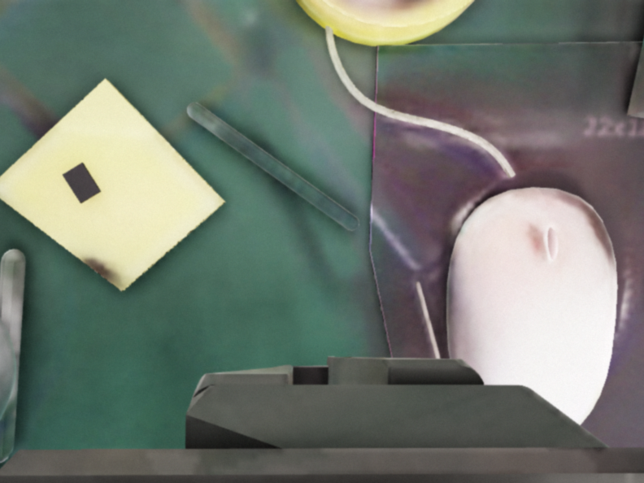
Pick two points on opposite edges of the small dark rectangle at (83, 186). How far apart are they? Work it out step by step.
True size ≈ 1.5 cm
Edge pixels: (72, 168), (90, 197)
Size in the image = √((90 - 72)² + (197 - 168)²) = 34 px
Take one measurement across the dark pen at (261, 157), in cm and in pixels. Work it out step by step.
True size ≈ 9.3 cm
Edge pixels: (187, 105), (357, 226)
Size in the image = √((357 - 187)² + (226 - 105)²) = 209 px
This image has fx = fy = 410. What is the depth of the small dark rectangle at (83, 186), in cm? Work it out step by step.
Distance = focal length · true size / size in the image = 410 · 1.5 / 34 = 18.1 cm
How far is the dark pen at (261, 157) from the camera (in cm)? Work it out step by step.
Distance = focal length · true size / size in the image = 410 · 9.3 / 209 = 18.2 cm
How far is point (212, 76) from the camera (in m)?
0.18
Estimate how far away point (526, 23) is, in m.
0.18
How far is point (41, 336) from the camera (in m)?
0.20
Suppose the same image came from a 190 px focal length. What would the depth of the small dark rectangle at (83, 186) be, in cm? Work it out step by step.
Distance = focal length · true size / size in the image = 190 · 1.5 / 34 = 8.4 cm
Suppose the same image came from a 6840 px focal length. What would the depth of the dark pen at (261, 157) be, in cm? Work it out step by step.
Distance = focal length · true size / size in the image = 6840 · 9.3 / 209 = 304.4 cm
